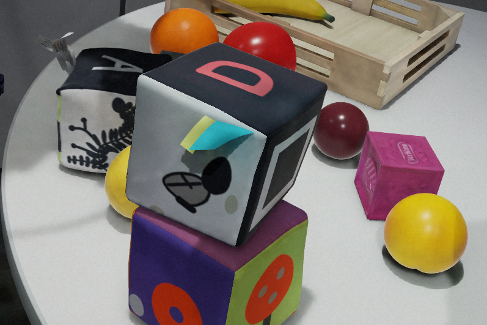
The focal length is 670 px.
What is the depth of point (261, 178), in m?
0.336
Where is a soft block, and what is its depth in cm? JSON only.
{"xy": [222, 286], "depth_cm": 35.2}
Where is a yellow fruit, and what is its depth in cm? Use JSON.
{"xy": [408, 230], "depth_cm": 47.7}
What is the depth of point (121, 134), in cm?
50.5
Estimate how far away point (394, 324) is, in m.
0.447
